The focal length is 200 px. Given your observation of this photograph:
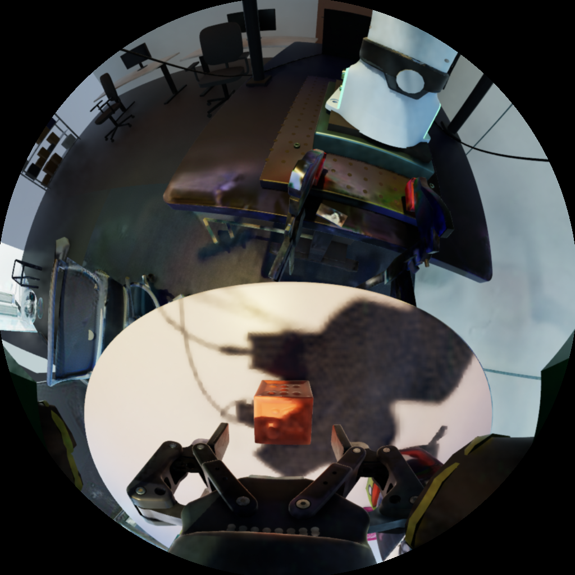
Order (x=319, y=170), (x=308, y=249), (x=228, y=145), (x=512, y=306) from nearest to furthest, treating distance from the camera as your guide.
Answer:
(x=319, y=170) → (x=228, y=145) → (x=512, y=306) → (x=308, y=249)

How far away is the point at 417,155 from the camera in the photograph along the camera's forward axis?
0.709 feet

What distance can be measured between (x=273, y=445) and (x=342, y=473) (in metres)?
0.174

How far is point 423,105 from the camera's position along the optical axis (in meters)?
0.137

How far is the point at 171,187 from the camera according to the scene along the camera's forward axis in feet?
0.936

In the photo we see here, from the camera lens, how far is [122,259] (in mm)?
1362

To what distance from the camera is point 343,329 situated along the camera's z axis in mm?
220

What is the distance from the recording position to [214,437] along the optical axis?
0.108m

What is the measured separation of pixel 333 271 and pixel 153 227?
60.10 inches

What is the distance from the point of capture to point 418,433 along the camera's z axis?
194 millimetres

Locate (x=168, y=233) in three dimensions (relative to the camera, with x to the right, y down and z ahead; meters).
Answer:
(-0.967, -0.439, 1.385)

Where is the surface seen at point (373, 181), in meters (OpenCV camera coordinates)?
(0.131, -0.162, 0.256)

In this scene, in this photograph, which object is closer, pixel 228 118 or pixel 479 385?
pixel 479 385

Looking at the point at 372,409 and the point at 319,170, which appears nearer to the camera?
the point at 372,409

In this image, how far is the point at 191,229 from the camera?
1385 mm

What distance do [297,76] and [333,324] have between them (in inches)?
26.67

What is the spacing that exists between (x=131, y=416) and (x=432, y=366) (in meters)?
0.454
